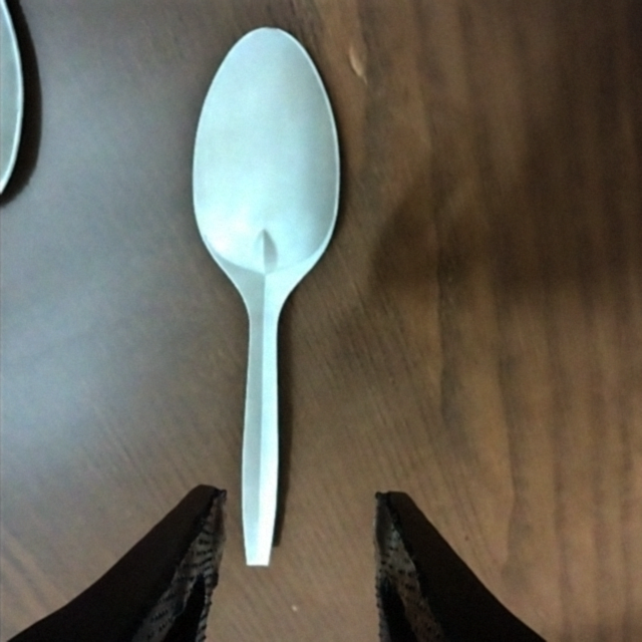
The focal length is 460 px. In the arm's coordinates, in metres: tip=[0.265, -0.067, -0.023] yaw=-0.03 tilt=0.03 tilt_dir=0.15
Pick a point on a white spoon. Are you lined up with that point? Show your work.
White spoon: pixel (252, 131)
Going straight down, the gripper lands at: (299, 368)
Offset right in the image ≈ -0.014 m
Offset up in the image ≈ 0.068 m
Image right, in the arm's axes = (cos(yaw), sin(yaw)) = (cos(-0.03), sin(-0.03)) = (1.000, -0.030)
Image up, in the arm's axes = (-sin(yaw), cos(yaw)) = (0.030, 1.000)
Move = offset right × image right + offset up × image up = -0.014 × (1.000, -0.030) + 0.068 × (0.030, 1.000) = (-0.012, 0.068) m
Target = tip + move = (0.265, -0.067) + (-0.012, 0.068) = (0.253, 0.001) m
Distance to move = √((-0.012)² + 0.068²) = 0.069 m
Lined up (within 0.02 m)? 0.069 ≥ 0.02, so no
